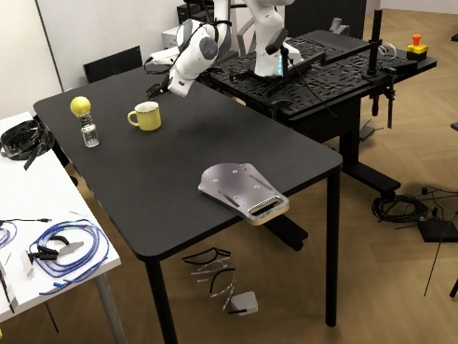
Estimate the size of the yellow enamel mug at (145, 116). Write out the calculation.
Physical size ≈ 12.4 cm
Edges: (127, 116), (159, 116)
Size in pixels = 159 - 127 = 32 px
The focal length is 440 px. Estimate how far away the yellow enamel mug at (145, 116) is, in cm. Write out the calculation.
Distance = focal length × physical size / size in pixels = 440 × 12.4 / 32 = 170.5 cm
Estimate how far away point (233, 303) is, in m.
1.791
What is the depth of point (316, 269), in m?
1.917
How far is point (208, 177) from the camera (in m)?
1.324
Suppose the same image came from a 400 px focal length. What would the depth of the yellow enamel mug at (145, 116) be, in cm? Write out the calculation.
Distance = focal length × physical size / size in pixels = 400 × 12.4 / 32 = 155.0 cm
